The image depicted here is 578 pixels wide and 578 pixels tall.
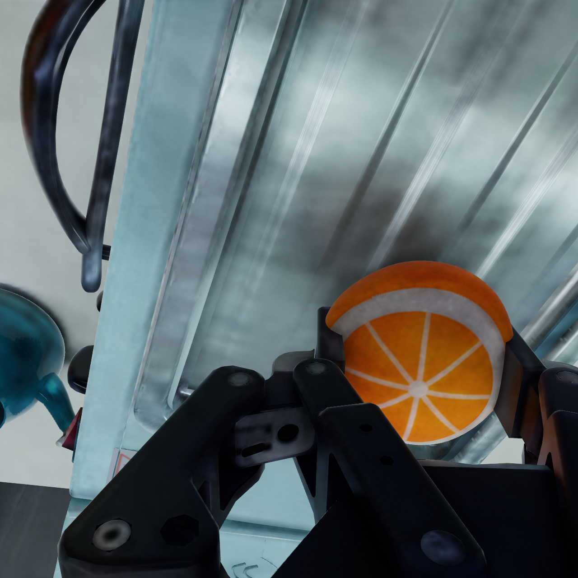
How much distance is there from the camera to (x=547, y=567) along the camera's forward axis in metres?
0.08

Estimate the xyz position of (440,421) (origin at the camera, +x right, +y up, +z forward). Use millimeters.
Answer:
(43, -37, 146)

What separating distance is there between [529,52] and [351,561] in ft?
0.43

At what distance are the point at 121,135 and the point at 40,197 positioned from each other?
7.9cm

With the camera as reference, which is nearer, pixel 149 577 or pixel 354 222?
pixel 149 577

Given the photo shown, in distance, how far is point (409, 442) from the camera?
0.16m

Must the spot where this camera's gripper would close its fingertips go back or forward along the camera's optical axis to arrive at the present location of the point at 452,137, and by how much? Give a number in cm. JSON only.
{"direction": "back", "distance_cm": 2.0}

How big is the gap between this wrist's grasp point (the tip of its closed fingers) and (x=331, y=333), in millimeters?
36

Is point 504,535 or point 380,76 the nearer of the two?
point 504,535

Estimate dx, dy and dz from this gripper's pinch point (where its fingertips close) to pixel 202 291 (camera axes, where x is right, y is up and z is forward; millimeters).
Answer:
(-67, 14, 1)

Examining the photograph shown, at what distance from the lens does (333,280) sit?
0.600 ft

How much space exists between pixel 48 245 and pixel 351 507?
1.214 ft

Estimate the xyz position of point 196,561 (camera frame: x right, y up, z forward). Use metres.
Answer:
(-0.013, -0.040, 0.075)

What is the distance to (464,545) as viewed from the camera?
2.84 inches

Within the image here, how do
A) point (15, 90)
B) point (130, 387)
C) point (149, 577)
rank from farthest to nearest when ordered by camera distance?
point (15, 90) > point (130, 387) > point (149, 577)

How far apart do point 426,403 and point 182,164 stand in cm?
9.4

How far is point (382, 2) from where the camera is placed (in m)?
0.13

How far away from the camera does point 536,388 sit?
0.13 metres

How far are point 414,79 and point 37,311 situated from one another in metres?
0.37

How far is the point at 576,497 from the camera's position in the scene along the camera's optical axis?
0.08 m

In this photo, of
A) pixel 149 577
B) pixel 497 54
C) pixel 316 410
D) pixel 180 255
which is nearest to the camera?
pixel 149 577

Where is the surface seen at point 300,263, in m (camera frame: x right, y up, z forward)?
(0.004, 0.009, 0.177)

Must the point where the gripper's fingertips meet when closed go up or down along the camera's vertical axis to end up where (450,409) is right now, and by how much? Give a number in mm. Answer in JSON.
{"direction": "down", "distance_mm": 19}

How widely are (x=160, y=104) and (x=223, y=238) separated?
1.70 inches

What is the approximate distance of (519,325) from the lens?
0.20m

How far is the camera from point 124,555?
0.246ft

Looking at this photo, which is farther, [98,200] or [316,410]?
[98,200]
